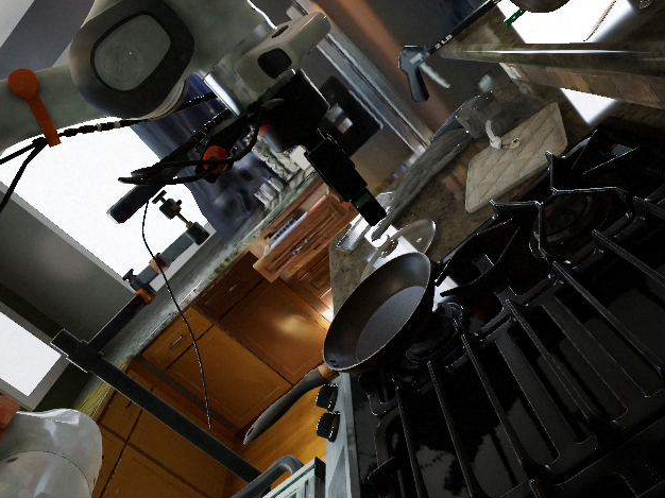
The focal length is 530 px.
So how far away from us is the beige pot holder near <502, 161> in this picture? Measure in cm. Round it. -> 97
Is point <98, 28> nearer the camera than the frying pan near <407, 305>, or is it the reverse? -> point <98, 28>
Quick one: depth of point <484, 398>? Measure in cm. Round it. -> 58
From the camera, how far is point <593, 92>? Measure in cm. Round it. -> 91
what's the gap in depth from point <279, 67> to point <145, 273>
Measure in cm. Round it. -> 48
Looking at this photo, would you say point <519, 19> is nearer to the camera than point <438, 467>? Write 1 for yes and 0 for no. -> 0
